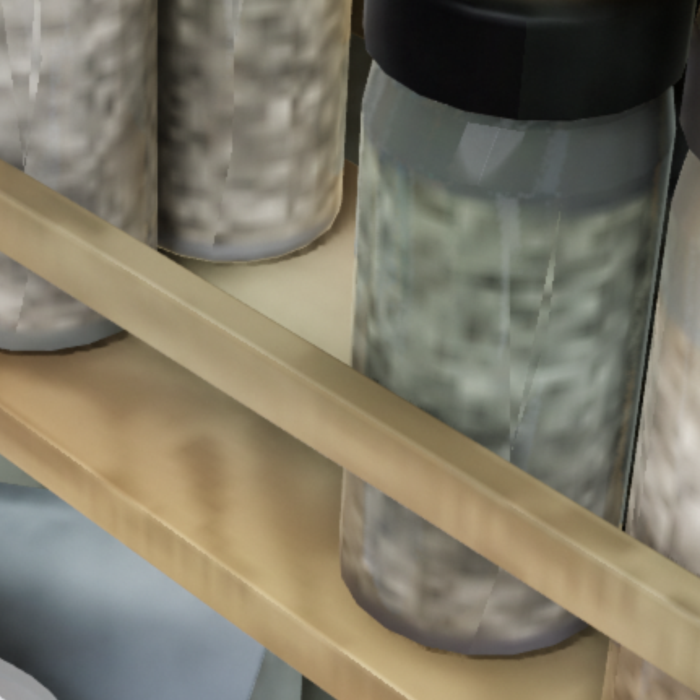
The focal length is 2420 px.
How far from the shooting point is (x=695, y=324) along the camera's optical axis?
27.1 cm

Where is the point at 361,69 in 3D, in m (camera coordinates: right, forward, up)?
(0.002, 0.444, 0.052)

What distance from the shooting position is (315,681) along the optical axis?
342mm

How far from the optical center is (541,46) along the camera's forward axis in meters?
0.28

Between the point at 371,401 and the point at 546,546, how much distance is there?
0.03 meters

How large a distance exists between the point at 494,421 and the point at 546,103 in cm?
4.7

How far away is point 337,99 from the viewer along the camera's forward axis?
407mm

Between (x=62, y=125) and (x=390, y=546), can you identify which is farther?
(x=62, y=125)

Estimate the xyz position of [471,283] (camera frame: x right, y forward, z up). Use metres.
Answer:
(0.015, 0.299, 0.008)

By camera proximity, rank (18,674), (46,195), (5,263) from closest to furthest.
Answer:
(46,195)
(5,263)
(18,674)

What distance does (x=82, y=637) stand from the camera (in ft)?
1.49

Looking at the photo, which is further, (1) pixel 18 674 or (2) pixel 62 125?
(1) pixel 18 674

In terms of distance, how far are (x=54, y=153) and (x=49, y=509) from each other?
13.2 cm

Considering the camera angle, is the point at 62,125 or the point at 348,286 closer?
the point at 62,125

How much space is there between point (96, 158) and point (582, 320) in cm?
10.0

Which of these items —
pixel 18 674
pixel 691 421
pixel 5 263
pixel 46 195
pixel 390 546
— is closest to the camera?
pixel 691 421

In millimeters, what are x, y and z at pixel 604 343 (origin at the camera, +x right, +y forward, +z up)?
(33, 308, 1)

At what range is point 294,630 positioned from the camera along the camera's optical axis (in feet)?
1.12

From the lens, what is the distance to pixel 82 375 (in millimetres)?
386

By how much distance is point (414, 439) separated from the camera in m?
0.31

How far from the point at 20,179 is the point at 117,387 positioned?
43 millimetres

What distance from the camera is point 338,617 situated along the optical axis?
1.118ft
